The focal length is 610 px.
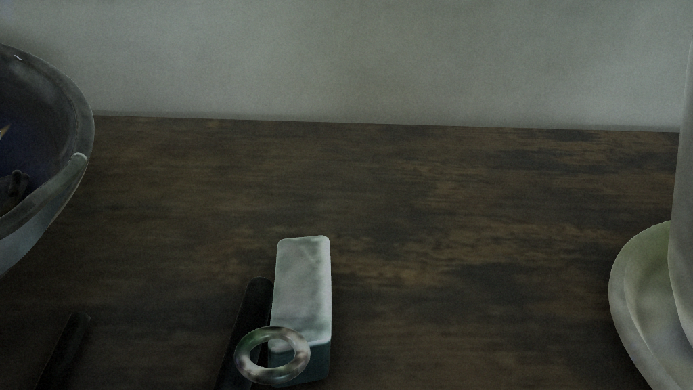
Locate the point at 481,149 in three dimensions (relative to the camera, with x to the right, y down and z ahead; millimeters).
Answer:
(77, -26, 349)

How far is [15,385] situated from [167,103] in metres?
0.22

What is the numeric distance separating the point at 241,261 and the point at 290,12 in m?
0.17

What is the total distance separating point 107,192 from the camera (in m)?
0.28

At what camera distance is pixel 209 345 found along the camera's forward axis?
20.1 cm

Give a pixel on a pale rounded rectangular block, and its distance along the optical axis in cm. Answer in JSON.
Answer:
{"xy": [297, 312], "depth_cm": 18.9}

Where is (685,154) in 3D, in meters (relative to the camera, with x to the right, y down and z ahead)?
(0.101, -0.012, 0.184)

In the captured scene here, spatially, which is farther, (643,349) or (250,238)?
(250,238)

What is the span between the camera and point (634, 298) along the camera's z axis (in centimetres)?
22.4

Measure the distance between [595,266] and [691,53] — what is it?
103 millimetres

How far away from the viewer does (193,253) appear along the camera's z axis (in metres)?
0.24

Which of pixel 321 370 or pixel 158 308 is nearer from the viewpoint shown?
pixel 321 370

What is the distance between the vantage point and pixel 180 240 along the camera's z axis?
252 mm

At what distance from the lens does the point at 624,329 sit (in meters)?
0.20

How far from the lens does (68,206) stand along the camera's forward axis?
0.884ft

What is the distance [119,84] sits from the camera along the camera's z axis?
1.193 ft

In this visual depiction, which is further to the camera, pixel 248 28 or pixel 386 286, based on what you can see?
pixel 248 28

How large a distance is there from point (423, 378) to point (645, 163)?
22.3 centimetres
